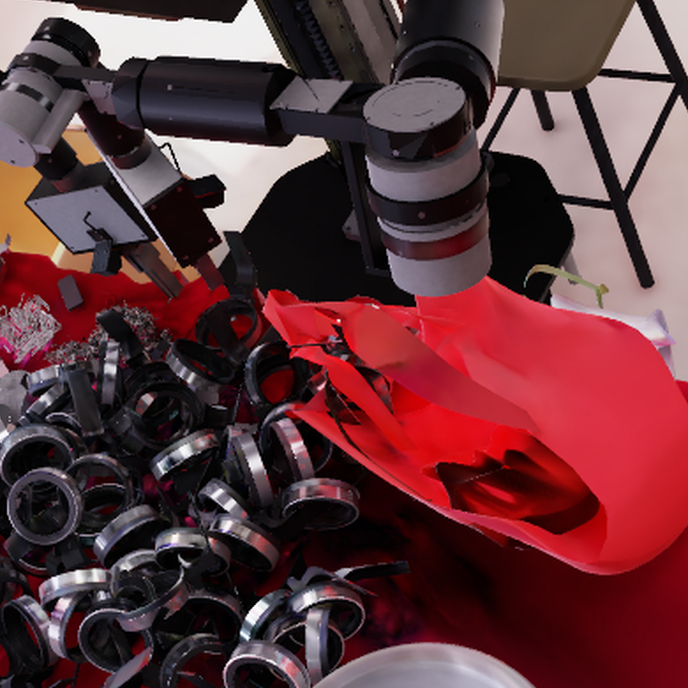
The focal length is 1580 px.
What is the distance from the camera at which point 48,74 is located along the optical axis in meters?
1.245

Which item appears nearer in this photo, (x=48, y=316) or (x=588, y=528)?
(x=588, y=528)

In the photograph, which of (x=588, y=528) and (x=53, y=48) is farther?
(x=588, y=528)

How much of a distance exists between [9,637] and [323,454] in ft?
1.161

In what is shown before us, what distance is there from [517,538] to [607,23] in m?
1.156

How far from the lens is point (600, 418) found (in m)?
1.348

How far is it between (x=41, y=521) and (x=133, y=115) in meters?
0.499

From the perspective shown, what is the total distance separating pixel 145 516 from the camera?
1.520 metres

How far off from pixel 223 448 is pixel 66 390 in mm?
181

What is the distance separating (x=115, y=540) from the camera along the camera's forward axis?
4.937 ft

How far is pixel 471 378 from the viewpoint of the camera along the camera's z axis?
1.423 m

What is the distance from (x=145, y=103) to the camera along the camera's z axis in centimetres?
119.2

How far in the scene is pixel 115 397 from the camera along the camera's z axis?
166.8cm

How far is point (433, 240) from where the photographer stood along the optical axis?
1143 mm

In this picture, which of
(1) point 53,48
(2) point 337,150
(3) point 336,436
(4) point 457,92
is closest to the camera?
(4) point 457,92

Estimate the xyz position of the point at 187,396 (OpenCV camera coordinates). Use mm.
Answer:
(-162, 54, 1633)

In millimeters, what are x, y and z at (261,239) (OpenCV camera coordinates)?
(-125, -161, 2409)
